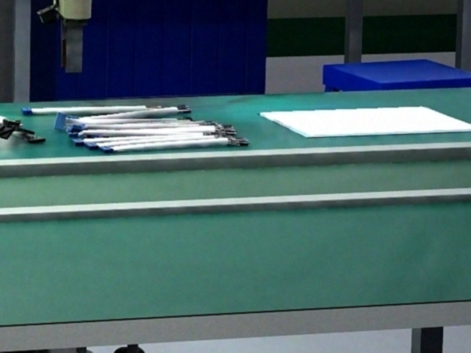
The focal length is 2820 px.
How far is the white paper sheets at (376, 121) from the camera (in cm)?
490.7
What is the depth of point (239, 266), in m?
3.641
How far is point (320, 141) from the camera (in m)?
4.518
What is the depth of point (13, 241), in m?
3.768
